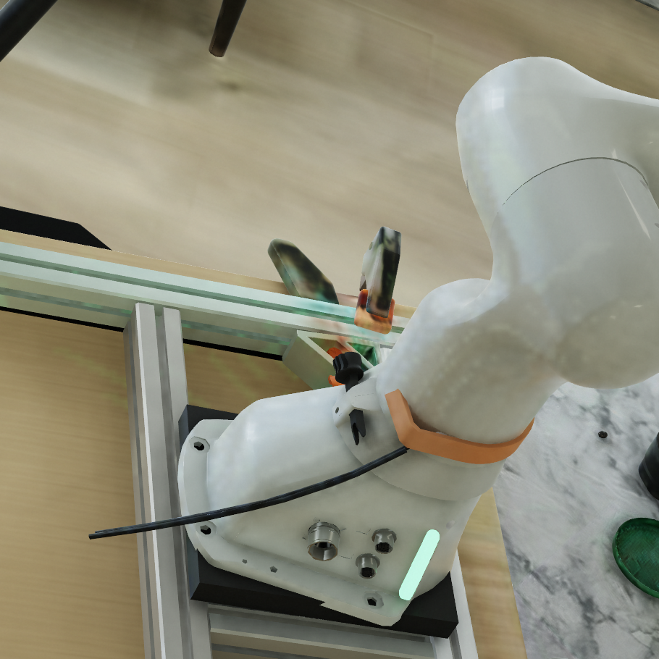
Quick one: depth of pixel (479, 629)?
It's roughly 1.67 meters from the lens.
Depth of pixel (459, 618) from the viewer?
Pixel (459, 618) sits about 1.62 meters away.
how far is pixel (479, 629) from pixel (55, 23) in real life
About 1.88 meters apart.
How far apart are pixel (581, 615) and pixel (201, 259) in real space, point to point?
Roughly 1.38 meters in a straight line.
